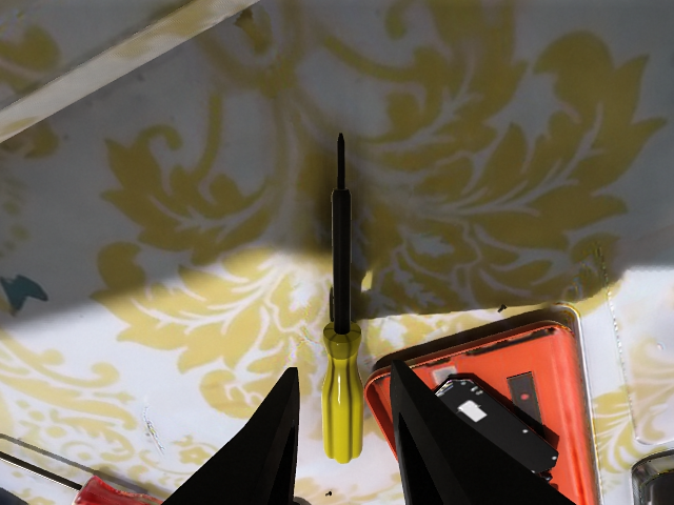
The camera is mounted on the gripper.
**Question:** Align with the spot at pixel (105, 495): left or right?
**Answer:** Left

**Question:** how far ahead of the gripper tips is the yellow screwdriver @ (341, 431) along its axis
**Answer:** Around 8 mm

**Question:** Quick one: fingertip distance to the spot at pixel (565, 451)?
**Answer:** Around 125 mm

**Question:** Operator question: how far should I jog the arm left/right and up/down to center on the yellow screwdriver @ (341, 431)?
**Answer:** 0 mm left, 34 mm down

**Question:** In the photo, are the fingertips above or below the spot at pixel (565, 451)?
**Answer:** Above

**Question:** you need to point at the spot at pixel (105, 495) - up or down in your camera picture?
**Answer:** Down

